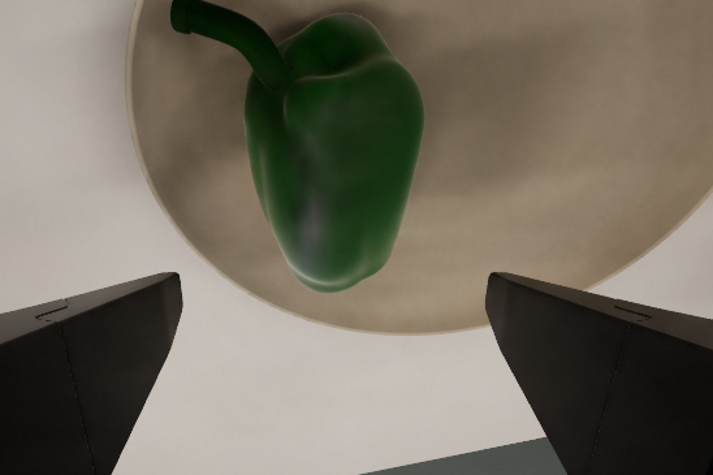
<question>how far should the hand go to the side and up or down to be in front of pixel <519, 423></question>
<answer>Right 14.0 centimeters, then down 21.6 centimeters</answer>
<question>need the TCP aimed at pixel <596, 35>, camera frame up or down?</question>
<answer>Up</answer>
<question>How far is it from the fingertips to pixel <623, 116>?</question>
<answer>About 15.6 centimeters</answer>
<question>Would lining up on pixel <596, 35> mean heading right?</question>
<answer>Yes</answer>
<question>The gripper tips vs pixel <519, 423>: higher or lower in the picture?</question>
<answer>Higher</answer>
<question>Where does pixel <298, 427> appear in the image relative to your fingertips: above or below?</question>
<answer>Below</answer>
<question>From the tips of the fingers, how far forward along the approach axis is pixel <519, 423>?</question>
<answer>About 17.9 centimeters</answer>
